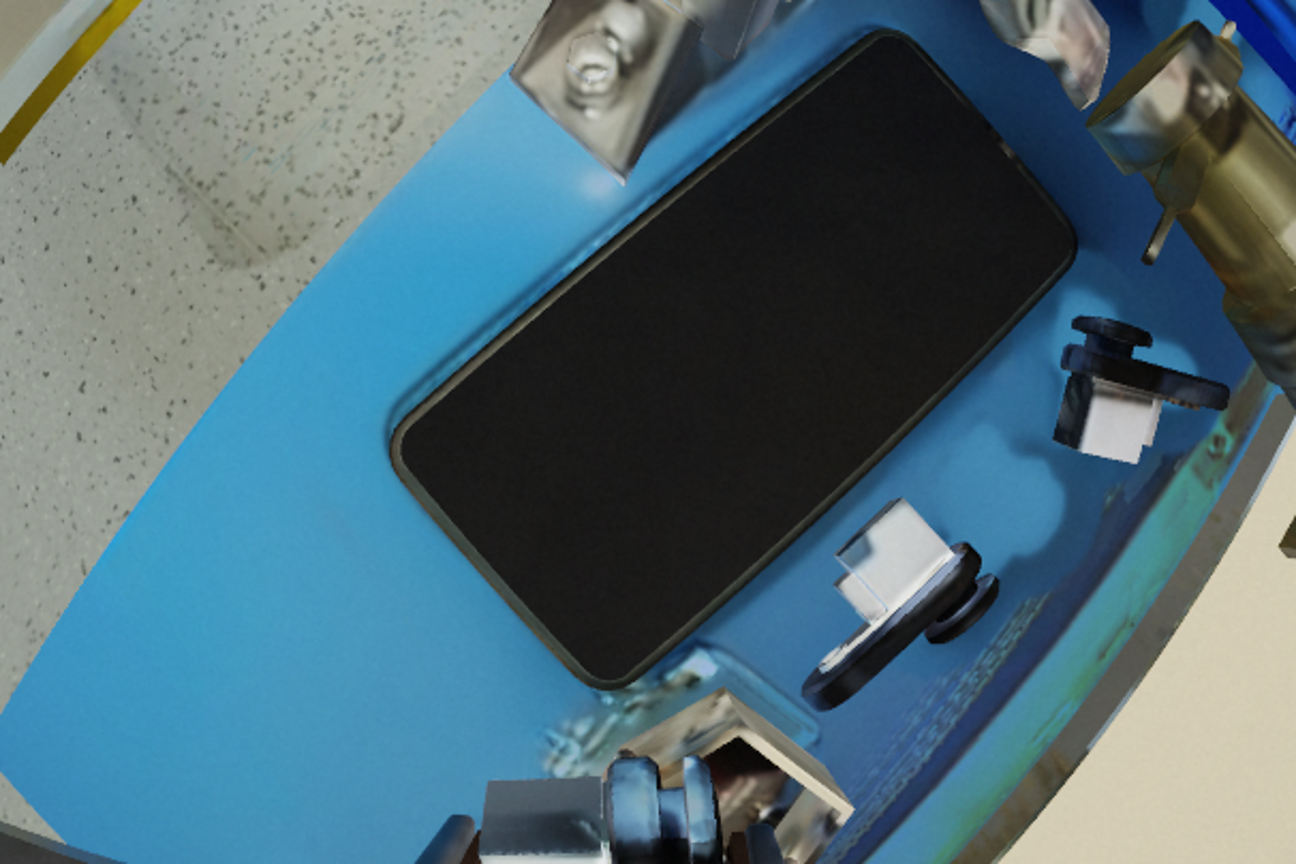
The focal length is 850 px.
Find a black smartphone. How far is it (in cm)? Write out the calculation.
Pixel: (531, 467)
Edges: (626, 225), (854, 485)
Apparent size = √((854 − 626)² + (485 − 225)²) = 346 px
Physical size ≈ 7.9 cm
Distance from the camera = focal length × physical size / apparent size = 850 × 7.9 / 346 = 19.4 cm
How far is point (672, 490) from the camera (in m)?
0.19
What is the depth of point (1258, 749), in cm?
13.6
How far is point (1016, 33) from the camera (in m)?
0.16
